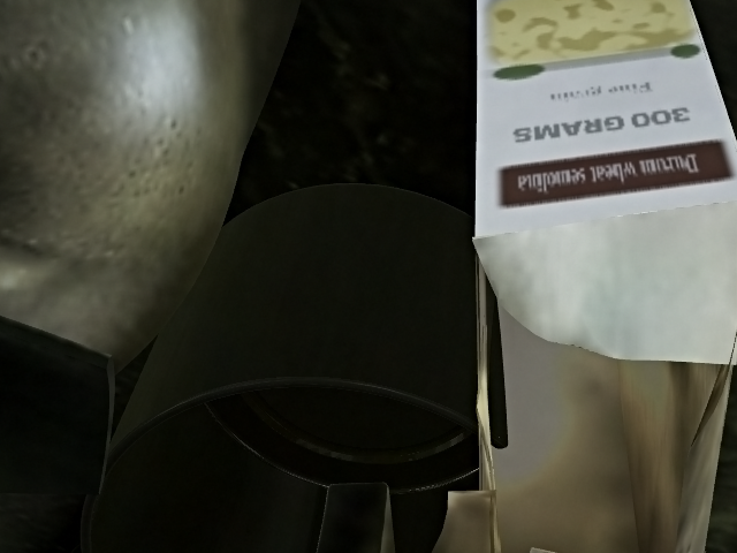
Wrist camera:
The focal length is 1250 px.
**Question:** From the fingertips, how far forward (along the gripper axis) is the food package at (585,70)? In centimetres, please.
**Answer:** Estimated 2.2 cm.

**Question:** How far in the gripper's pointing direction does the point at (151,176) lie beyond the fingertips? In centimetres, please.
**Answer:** 4.1 cm forward.

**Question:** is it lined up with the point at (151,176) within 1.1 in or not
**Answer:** no

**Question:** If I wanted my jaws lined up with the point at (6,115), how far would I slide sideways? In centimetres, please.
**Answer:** Roughly 7.3 cm to the left.

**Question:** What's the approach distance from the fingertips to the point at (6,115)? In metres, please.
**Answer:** Still 0.027 m.

